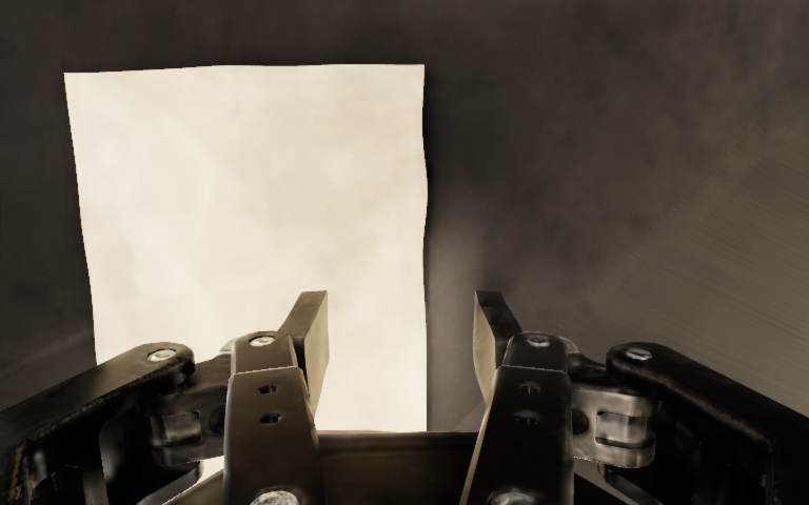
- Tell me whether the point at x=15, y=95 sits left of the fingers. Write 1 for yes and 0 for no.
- 1
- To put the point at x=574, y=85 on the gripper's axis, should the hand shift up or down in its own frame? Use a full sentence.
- To aim directly at the point at x=574, y=85, the end effector must shift, in its own frame, up.
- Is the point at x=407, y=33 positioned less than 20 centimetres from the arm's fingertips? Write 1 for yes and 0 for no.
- 1
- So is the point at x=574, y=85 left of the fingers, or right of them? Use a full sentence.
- Relative to the gripper, the point at x=574, y=85 is on the right.
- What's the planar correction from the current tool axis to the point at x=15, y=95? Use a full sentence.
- In the gripper frame, pointing the fingers straight at the point at x=15, y=95 calls for a shift of 4.5 inches to the left and 2.5 inches up.
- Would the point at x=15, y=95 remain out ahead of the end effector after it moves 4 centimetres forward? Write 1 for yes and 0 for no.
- 0
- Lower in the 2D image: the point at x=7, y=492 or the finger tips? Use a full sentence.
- In the 2D image, the point at x=7, y=492 appears lower than the finger tips.
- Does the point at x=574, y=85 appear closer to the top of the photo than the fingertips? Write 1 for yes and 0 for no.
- 1.
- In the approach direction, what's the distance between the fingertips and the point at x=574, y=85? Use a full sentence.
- Projected onto the approach axis, the distance from the fingertips to the point at x=574, y=85 comes to 0.8 inches.
